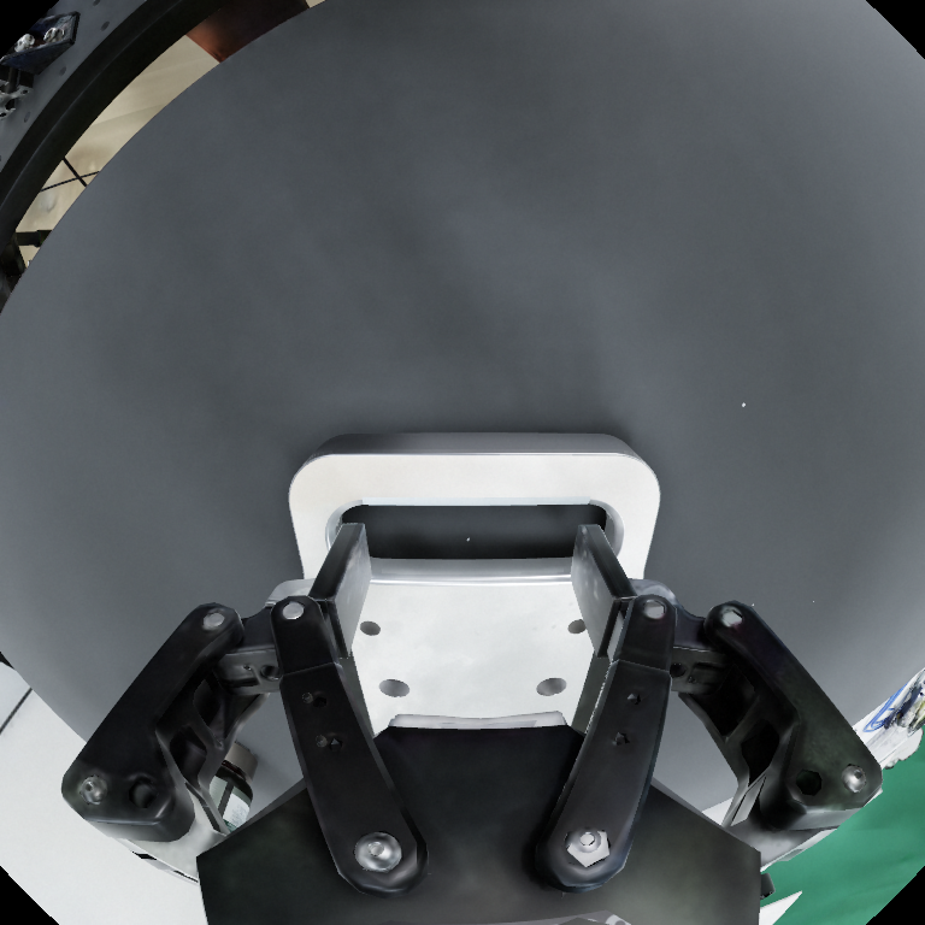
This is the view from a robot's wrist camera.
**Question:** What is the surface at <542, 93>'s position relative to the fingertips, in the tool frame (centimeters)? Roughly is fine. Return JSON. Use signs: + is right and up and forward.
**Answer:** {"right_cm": 2, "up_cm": 15, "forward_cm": 2}

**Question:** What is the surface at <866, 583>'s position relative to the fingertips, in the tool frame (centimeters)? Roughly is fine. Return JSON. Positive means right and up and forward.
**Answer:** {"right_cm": 26, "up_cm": -7, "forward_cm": 2}

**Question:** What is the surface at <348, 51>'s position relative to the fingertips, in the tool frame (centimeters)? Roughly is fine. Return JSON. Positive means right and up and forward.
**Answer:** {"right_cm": -4, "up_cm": 17, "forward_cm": 2}

